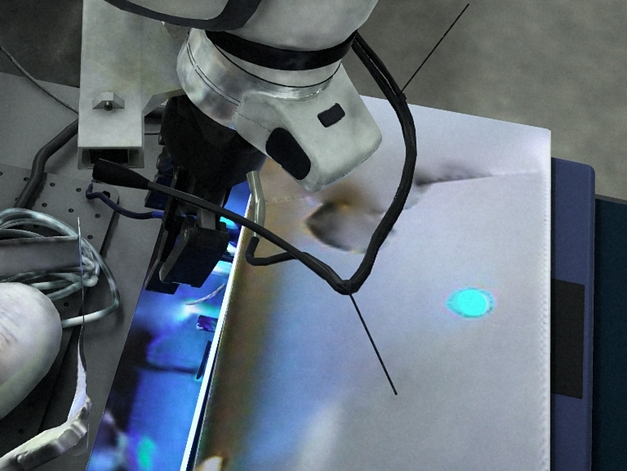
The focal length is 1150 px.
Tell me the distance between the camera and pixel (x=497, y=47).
239.7 cm
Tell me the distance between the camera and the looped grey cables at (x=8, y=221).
103.9 cm
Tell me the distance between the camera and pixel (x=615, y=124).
230.3 cm
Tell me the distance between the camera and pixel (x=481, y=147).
101.7 cm
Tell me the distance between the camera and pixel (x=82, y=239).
104.0 cm
